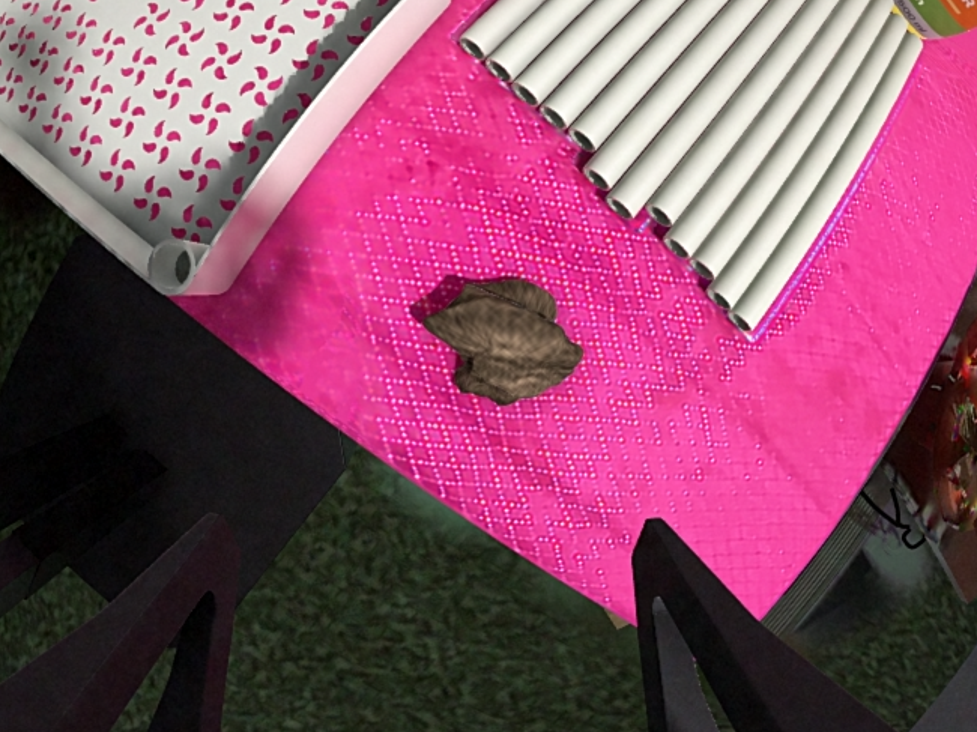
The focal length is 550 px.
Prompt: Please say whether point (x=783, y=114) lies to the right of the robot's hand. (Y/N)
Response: Y

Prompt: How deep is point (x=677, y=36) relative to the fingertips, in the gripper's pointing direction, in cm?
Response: 24.1 cm

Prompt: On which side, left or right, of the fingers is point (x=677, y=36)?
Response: right

